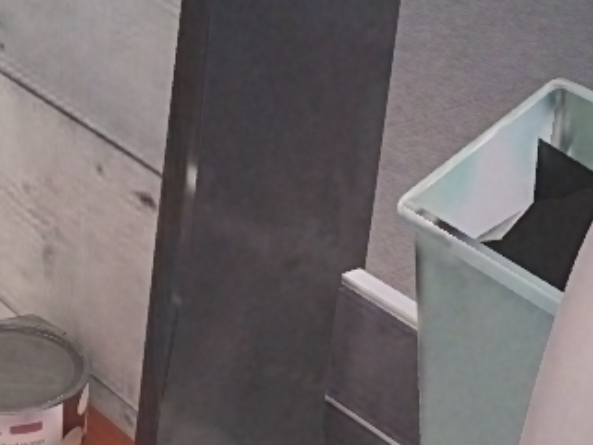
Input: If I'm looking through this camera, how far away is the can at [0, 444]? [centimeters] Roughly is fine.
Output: Roughly 57 centimetres.
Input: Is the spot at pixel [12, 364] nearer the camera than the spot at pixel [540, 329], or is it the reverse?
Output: The spot at pixel [540, 329].
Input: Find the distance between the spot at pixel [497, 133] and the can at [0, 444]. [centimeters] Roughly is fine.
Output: Roughly 24 centimetres.
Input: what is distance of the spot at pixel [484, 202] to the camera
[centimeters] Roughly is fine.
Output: Roughly 44 centimetres.
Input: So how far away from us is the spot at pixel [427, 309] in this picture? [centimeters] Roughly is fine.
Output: Roughly 43 centimetres.
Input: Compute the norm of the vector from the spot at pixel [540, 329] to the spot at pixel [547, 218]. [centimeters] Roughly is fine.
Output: Roughly 5 centimetres.
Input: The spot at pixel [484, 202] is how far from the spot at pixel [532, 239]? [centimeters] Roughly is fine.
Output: Roughly 2 centimetres.
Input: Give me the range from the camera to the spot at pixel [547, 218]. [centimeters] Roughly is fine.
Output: Roughly 44 centimetres.
